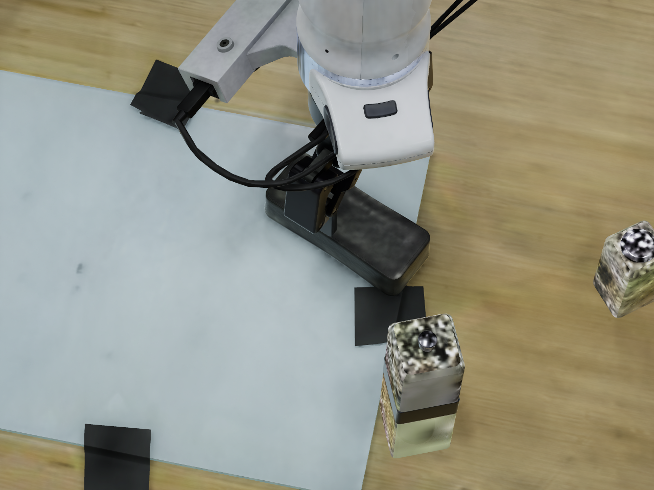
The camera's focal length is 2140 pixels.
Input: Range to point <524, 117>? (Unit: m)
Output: About 1.72 metres.
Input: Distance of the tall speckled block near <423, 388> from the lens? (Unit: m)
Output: Approximately 1.47 metres.
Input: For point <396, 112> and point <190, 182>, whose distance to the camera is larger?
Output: Point <190, 182> sits farther back.
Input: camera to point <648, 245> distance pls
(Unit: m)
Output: Estimated at 1.58 metres.
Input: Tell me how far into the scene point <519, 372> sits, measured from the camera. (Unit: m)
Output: I'd say 1.62 metres.
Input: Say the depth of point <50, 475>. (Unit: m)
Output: Its depth is about 1.58 metres.
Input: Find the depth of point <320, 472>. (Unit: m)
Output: 1.58 metres.
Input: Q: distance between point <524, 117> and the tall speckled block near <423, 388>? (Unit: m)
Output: Straight line: 0.33 metres.
